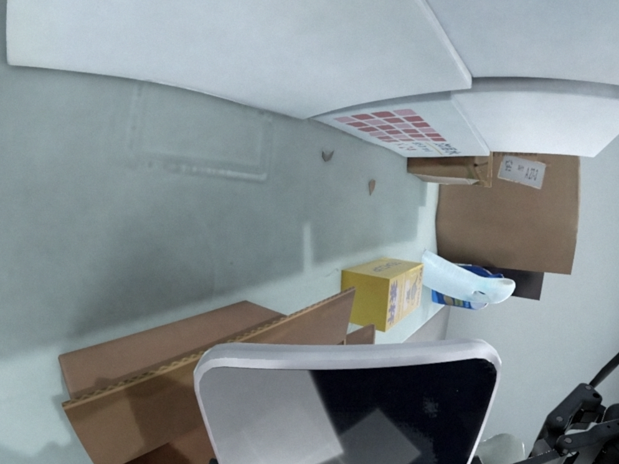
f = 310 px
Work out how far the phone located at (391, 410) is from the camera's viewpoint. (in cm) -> 6.3 cm.
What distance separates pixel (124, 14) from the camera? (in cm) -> 12.6 cm.
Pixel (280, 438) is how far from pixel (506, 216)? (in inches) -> 34.0 in.
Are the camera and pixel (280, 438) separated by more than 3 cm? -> Yes.
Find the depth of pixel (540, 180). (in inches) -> 25.7 in.
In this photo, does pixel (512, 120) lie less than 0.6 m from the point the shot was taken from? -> Yes.
